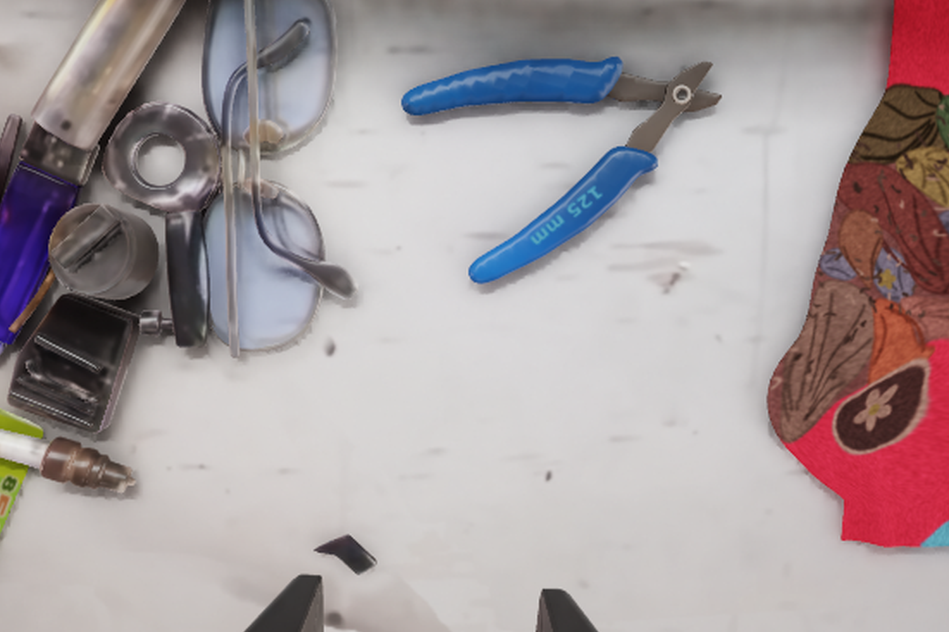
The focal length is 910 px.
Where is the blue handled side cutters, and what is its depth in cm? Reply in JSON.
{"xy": [476, 90], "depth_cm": 32.6}
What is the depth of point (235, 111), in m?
0.33
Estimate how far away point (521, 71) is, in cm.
32.5
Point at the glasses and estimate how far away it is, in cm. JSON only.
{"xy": [274, 31], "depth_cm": 33.0}
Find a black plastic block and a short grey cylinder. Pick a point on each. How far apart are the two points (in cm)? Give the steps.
Black plastic block: at (71, 355), depth ≈ 34.0 cm
Short grey cylinder: at (117, 260), depth ≈ 32.8 cm
Difference across the image ≈ 4.1 cm
Depth difference = 34.0 - 32.8 = 1.2 cm
Straight-line distance = sqrt(difference across the image^2 + depth difference^2) = sqrt(4.1^2 + 1.2^2) = 4.3 cm
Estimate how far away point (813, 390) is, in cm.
34.1
